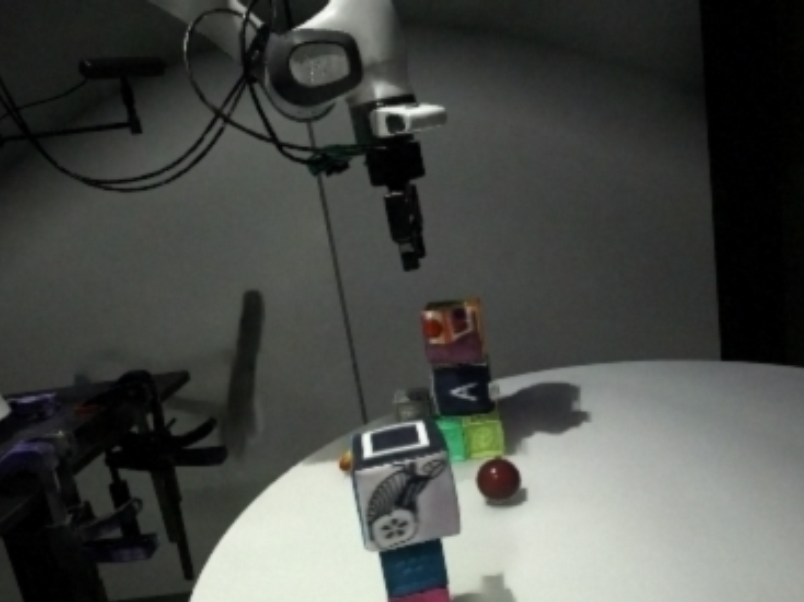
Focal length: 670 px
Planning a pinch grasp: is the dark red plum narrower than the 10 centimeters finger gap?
yes
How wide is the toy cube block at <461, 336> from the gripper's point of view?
8.4 centimeters
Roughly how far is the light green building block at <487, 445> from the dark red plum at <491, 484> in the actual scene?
14.1 centimeters
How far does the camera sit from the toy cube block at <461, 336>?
91.3 centimeters
